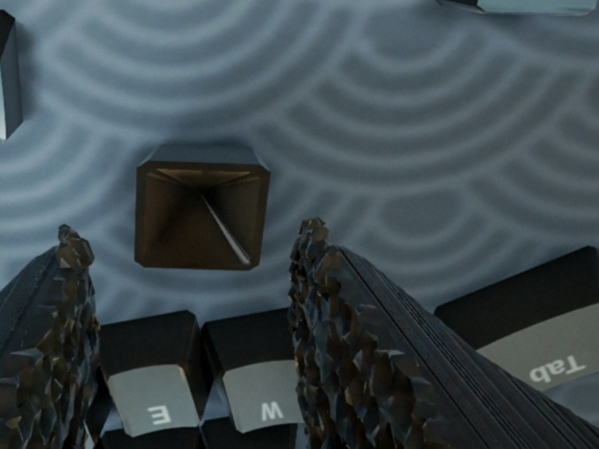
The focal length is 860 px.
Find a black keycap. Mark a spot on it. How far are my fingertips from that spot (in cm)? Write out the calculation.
Where the fingertips would meet: at (195, 279), depth ≈ 10.0 cm
Black keycap: at (216, 190), depth ≈ 12.2 cm
Ahead = object depth − fingertip depth = 12.2 − 10.0 = 2.2 cm
Right of the fingertips ≈ 0.4 cm
Down from the fingertips ≈ -1.0 cm
Straight-line distance = √(ahead² + right² + down²) = √(2.2² + 0.4² + (-1.0)²) = 2.4 cm
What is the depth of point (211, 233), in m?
0.124
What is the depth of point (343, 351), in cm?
7.6
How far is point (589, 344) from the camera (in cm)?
13.4
